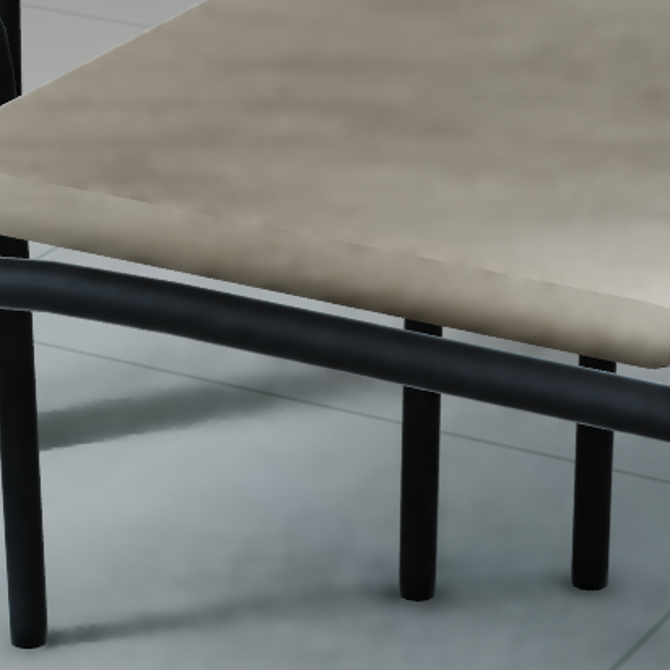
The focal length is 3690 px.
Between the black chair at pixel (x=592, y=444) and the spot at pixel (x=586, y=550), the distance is 0.07 m.
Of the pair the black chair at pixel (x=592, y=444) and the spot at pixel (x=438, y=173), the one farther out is the black chair at pixel (x=592, y=444).
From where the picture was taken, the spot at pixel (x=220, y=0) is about 1.76 m away.
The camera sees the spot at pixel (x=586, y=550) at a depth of 2.13 m.
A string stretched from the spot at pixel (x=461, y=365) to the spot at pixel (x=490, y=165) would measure 0.13 m.
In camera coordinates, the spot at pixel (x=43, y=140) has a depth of 1.58 m.
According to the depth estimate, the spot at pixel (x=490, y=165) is 1.55 m from the camera.
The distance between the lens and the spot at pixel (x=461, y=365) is 1.45 m.
